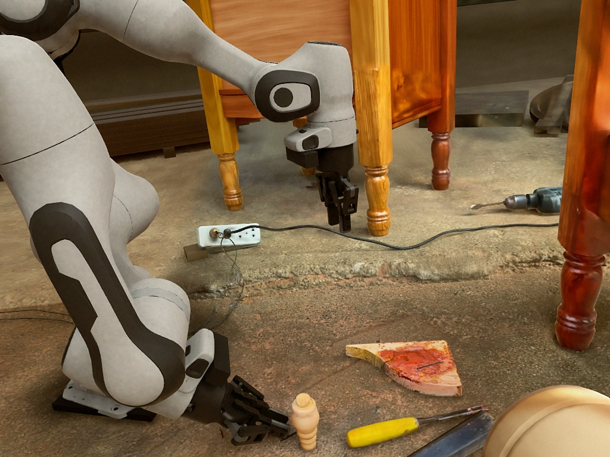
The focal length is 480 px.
> Need depth of the wooden board seen at [431, 378] from the camera. Roughly is fine.
Its depth is about 33 inches.
> Would you say the small turned wooden post seen at [308, 418] or the black power cord seen at [531, 225] is farther from the camera?
The black power cord is further.
> If I drew a straight line from the wooden board seen at [431, 378] to the electric drill seen at [544, 196], how long would it be? Roughly is fine.
Approximately 30 inches.
